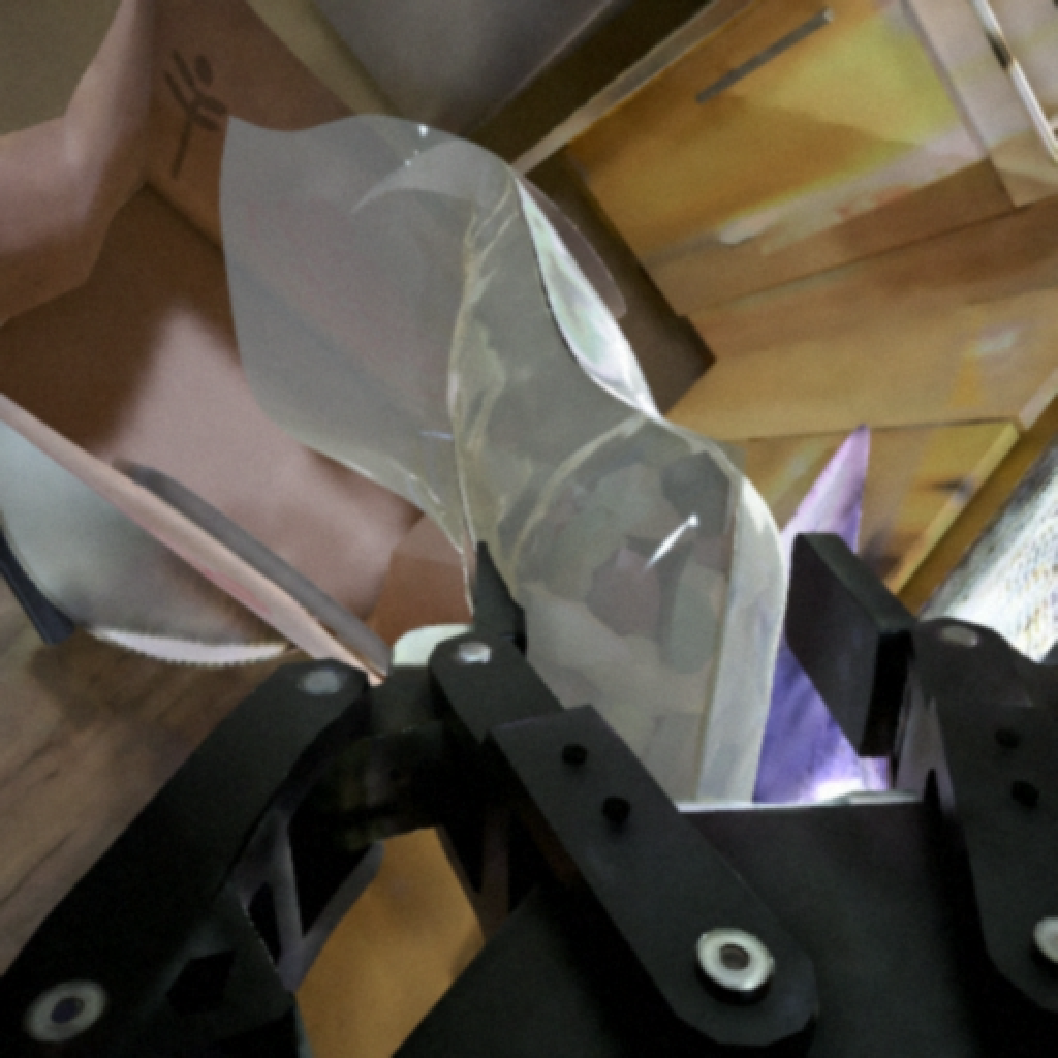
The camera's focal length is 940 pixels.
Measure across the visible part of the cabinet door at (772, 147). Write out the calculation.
Physical size ≈ 29.2 cm
Endpoints: (714, 39), (838, 268)
Apparent size = √((838 - 714)² + (268 - 39)²) = 260 px
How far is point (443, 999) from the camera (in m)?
0.07
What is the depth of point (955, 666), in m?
0.12
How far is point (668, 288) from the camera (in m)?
1.39
